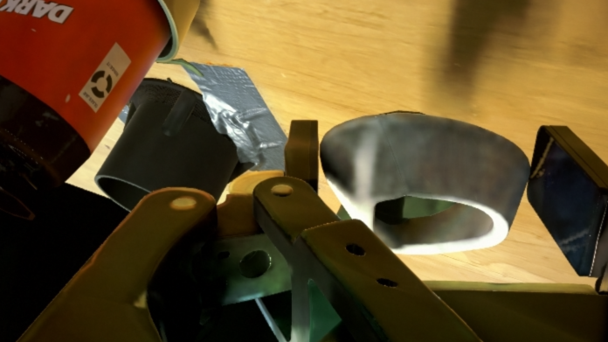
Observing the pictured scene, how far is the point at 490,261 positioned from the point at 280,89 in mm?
194

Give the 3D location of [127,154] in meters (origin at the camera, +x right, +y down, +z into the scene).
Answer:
(-0.111, -0.010, 0.392)

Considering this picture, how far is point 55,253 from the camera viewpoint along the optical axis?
3.288ft

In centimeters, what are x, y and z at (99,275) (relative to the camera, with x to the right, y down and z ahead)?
(-3.1, 1.6, 9.3)

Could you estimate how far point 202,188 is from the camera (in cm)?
40.0

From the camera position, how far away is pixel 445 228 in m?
0.199

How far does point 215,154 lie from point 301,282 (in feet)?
1.029

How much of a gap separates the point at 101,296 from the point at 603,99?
0.224m

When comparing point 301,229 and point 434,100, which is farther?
point 434,100

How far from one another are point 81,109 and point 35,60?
2.5 centimetres

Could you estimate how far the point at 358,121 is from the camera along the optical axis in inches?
4.95

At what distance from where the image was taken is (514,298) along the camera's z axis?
0.307 ft

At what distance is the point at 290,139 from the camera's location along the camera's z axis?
147 mm

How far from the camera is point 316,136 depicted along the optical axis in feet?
0.491

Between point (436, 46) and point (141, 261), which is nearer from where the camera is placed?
point (141, 261)

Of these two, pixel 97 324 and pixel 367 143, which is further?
pixel 367 143

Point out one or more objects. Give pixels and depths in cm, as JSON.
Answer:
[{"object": "hollow tapered ring", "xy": [457, 190], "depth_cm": 12.6}]

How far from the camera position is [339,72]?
1.020ft
